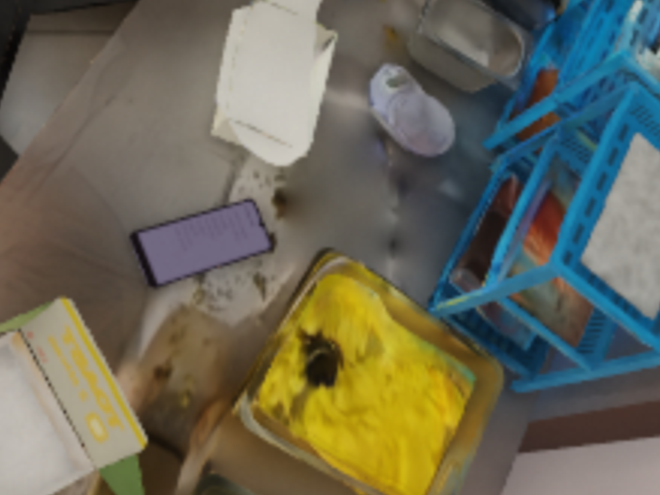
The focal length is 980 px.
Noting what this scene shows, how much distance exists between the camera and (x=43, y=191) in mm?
1192

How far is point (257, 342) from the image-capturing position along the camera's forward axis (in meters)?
1.252

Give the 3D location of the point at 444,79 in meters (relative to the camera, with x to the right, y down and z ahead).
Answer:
(0.176, -0.252, 1.476)

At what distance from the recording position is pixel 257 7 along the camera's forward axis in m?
1.296

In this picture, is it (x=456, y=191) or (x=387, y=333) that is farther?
(x=456, y=191)

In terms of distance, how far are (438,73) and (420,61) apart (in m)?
0.033

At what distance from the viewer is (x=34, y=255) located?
1170 mm

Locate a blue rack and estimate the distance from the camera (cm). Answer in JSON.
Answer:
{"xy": [607, 37], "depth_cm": 144.8}

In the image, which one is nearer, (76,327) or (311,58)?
(76,327)

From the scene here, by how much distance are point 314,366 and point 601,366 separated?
1.184 feet

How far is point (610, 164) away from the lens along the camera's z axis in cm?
119.3

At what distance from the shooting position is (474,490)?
4.347 feet

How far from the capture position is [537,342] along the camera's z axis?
54.45 inches

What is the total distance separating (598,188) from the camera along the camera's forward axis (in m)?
1.174

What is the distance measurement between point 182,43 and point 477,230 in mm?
468

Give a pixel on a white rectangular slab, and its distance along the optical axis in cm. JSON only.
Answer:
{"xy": [652, 221], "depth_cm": 116.4}

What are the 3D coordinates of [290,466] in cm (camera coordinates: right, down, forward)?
(-4.5, 27.2, 122.9)

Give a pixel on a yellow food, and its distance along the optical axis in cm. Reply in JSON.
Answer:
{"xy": [417, 402], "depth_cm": 127.5}

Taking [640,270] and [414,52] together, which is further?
[414,52]

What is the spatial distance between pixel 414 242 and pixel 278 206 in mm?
205

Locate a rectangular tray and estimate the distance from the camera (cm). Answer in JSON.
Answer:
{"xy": [486, 396], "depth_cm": 129.4}
